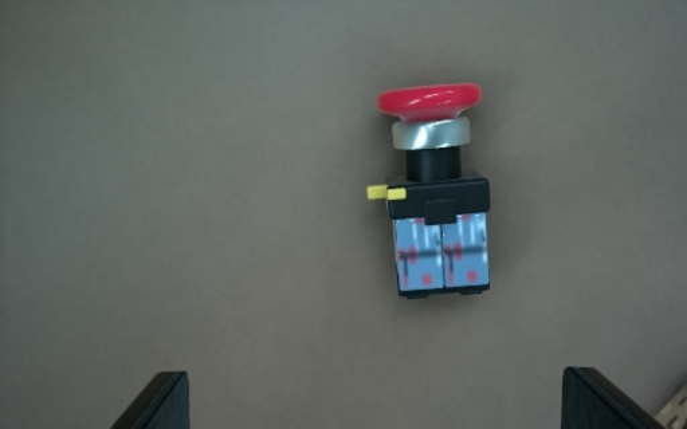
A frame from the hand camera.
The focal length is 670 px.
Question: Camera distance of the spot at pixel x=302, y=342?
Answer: 29.4 centimetres.

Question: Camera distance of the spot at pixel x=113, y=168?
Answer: 28.9 centimetres.

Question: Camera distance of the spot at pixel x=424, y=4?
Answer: 27.8 centimetres.

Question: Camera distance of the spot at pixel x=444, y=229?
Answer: 25.6 centimetres.

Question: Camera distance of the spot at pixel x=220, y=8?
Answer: 28.0 centimetres.

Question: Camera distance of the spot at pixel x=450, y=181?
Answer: 25.3 centimetres.

